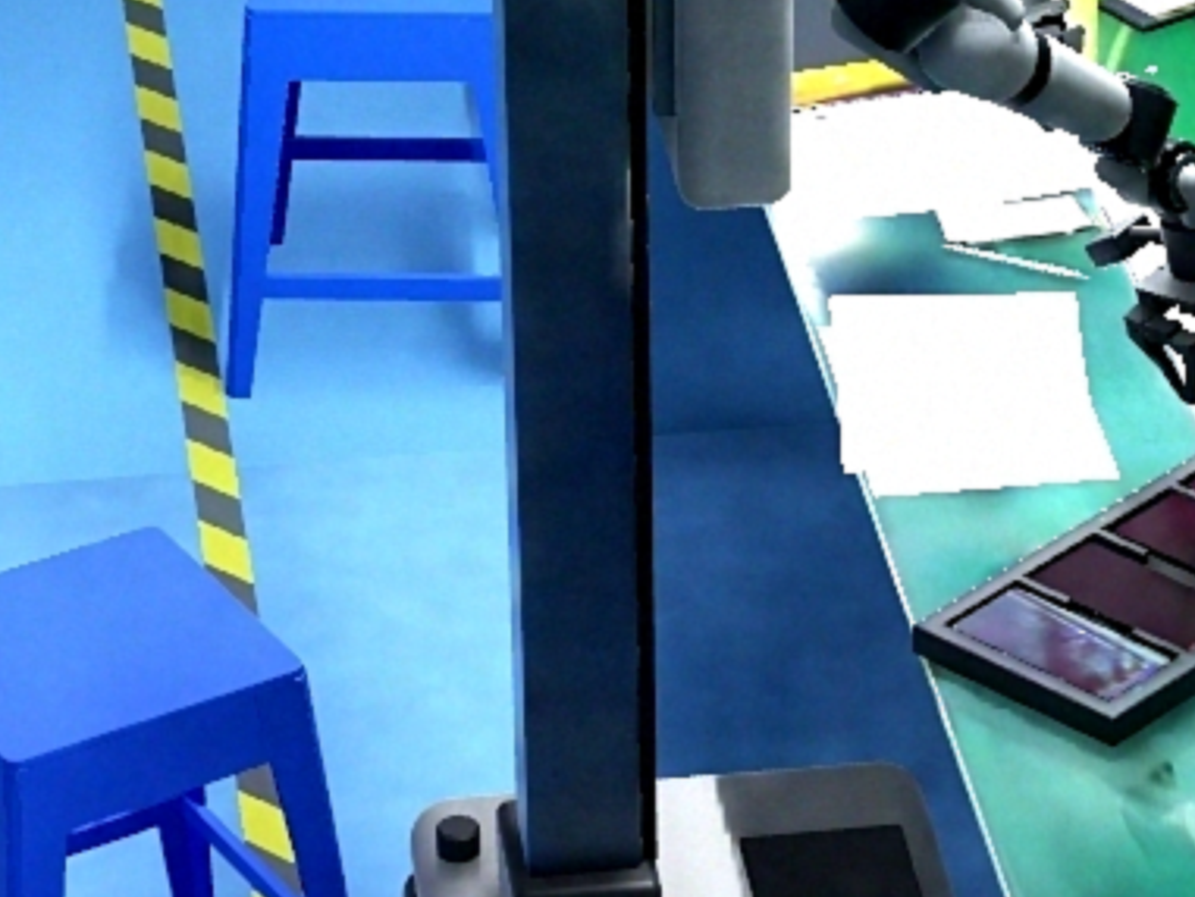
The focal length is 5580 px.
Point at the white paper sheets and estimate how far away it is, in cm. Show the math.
Pixel: (936, 403)
Edges: (837, 382), (1085, 382)
Size in the image = 1085 - 837 = 248 px
Physical size ≈ 20.8 cm
Distance = focal length * physical size / size in the image = 5580 * 20.8 / 248 = 468.0 cm
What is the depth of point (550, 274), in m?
4.532
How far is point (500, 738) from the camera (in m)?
5.543
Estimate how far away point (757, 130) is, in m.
4.458
